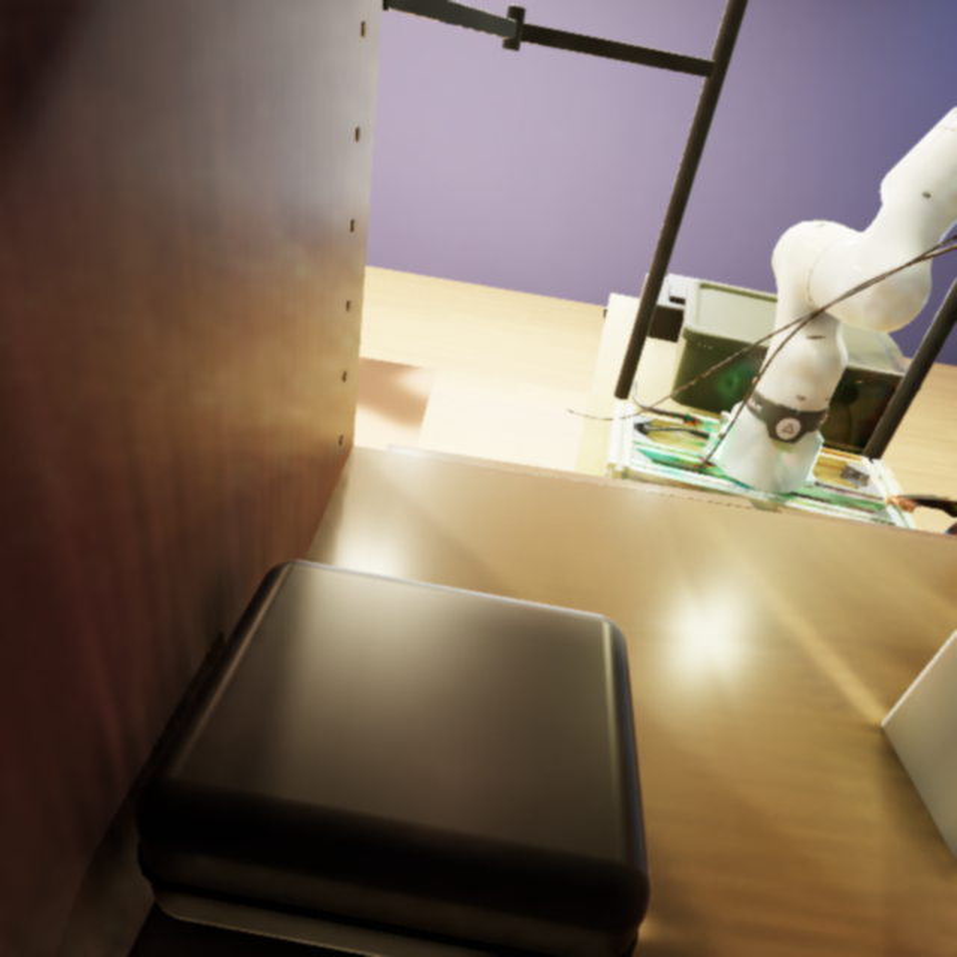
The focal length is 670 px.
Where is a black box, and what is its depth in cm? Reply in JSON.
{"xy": [388, 752], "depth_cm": 13.5}
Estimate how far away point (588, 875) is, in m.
0.121
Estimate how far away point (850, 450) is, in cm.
135.8
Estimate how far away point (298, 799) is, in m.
0.125
